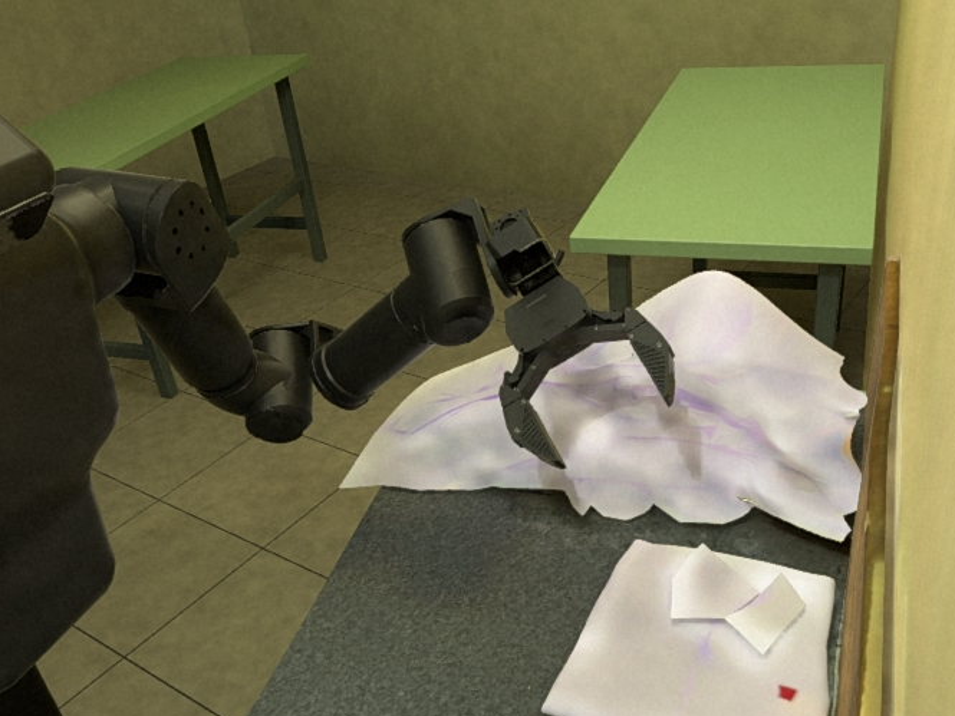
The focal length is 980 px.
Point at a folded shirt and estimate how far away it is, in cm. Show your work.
Position in the image: (721, 634)
Edges: (584, 626), (828, 689)
Span in pixels = sqrt((828 - 584)^2 + (689 - 626)^2) = 252 px
True span ≈ 23.4 cm
Depth = focal length * true span / span in pixels = 980 * 23.4 / 252 = 91.0 cm
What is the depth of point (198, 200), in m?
0.87
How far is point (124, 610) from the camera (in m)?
2.21
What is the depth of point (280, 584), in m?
2.23
